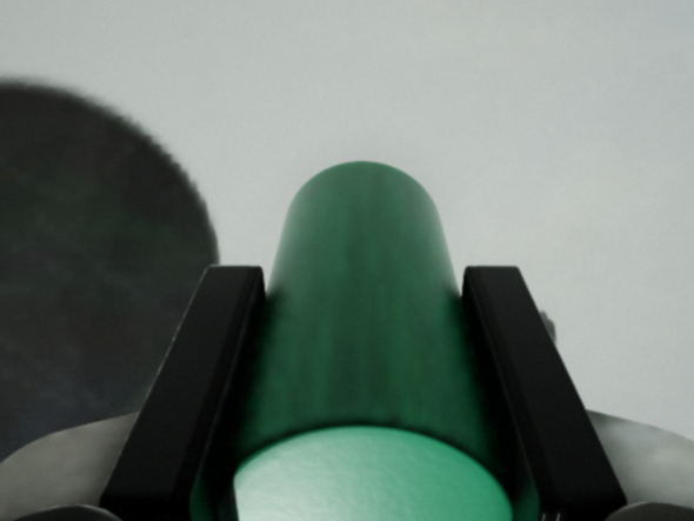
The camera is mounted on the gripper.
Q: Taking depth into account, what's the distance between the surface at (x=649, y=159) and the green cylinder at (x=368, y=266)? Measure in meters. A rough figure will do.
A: 0.10 m
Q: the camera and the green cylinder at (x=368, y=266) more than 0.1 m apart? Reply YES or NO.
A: NO
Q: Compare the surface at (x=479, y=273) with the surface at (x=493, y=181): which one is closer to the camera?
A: the surface at (x=479, y=273)
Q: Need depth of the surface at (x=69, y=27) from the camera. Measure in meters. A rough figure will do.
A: 0.13 m
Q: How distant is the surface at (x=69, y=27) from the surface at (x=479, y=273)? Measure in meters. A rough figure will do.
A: 0.11 m
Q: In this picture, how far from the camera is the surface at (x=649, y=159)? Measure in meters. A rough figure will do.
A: 0.14 m
